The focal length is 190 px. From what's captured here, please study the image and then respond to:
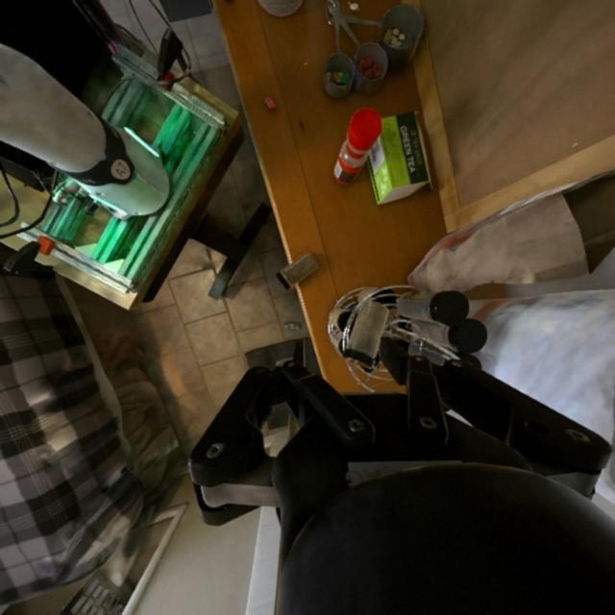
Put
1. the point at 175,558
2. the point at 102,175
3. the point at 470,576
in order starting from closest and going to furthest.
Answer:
the point at 470,576 < the point at 102,175 < the point at 175,558

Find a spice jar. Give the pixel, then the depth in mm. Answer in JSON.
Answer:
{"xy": [363, 326], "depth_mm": 276}

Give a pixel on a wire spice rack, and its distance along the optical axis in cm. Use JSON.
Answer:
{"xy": [352, 306], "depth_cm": 46.4}

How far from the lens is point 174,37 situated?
1.392ft

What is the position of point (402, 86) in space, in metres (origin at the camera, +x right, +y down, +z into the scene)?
(0.213, -0.496, 0.435)

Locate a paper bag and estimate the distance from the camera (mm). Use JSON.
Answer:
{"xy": [563, 251], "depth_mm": 202}

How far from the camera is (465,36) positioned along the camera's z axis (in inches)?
13.13

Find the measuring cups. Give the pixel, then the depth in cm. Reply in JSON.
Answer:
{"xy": [410, 25], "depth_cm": 40.3}

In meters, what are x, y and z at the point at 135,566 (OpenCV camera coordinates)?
(-0.925, 1.389, 1.039)

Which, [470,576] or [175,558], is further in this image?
[175,558]

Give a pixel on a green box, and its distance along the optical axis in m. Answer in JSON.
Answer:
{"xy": [399, 163], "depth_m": 0.382}

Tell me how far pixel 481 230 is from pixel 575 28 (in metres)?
0.243

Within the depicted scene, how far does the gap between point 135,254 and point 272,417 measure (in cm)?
131.5

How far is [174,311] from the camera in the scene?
129.6cm

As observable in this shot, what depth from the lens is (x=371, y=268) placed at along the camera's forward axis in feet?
1.528

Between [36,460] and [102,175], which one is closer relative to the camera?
[102,175]

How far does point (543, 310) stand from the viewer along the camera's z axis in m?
0.235

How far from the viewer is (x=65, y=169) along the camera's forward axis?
1.058ft

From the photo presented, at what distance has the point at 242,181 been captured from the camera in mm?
1256

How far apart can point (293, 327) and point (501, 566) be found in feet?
4.283

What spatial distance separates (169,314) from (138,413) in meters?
0.594

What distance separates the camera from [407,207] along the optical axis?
0.459 m
